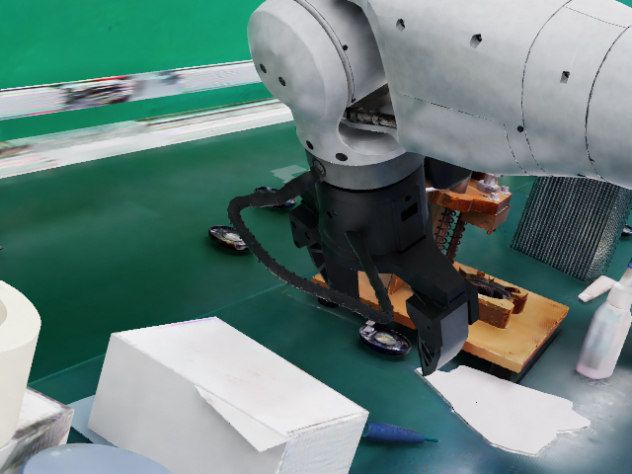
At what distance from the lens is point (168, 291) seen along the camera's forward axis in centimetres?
113.4

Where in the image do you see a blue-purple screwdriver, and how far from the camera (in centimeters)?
(368, 431), 97.9 centimeters

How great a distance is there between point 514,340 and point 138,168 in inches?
16.67

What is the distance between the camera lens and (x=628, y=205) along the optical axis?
147.6 centimetres

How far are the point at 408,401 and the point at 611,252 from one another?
50.0 centimetres

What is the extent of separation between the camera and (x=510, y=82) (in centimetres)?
70.1

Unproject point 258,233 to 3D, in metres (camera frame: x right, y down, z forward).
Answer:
(-0.052, -0.003, 1.323)

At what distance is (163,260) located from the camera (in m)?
1.19

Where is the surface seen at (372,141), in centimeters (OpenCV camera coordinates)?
(3.3, -5.5, 84.7)

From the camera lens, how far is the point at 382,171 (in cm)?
86.0

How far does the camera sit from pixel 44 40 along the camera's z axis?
1361mm

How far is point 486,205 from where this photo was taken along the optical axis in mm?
1188

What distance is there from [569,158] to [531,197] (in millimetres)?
790

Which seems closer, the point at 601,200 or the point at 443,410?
the point at 443,410

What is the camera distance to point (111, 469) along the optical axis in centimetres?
75.8

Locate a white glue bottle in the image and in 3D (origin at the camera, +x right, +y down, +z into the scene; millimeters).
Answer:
(599, 336), at (232, 81, 1200)

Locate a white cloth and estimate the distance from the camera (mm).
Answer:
(530, 421), 1089 mm

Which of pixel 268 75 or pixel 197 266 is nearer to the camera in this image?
pixel 268 75

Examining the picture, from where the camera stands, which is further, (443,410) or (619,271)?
(619,271)

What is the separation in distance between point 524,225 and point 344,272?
1.663ft

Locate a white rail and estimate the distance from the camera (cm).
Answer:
(68, 100), 132.9 cm
